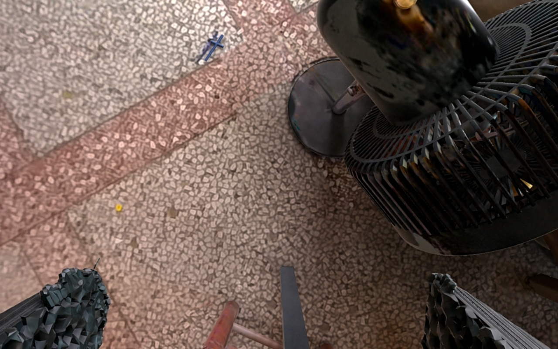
the spot at pixel 51,126 z distance from camera: 1.3 meters
the wooden chair at 223,332 z distance from camera: 1.0 meters
the spot at pixel 39,12 z distance from camera: 1.3 meters
the spot at pixel 278,317 z distance from camera: 1.3 meters
